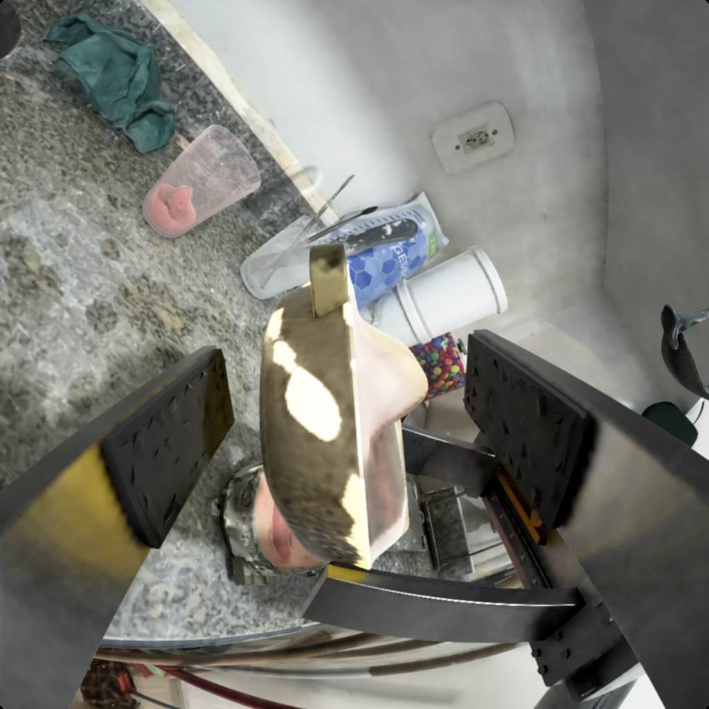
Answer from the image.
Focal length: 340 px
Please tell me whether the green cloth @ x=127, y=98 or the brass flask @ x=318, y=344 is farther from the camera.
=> The green cloth is deeper.
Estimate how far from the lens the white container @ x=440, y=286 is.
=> Somewhere near 0.503 m.
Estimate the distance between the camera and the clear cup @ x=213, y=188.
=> About 0.228 m from the camera.
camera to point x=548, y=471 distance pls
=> 0.048 m or so.
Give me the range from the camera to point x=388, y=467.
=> Roughly 0.071 m.
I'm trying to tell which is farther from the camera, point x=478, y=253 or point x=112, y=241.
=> Probably point x=478, y=253.
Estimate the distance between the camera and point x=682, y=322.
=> Maybe 0.224 m.
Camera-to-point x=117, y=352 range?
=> It's about 0.186 m away.
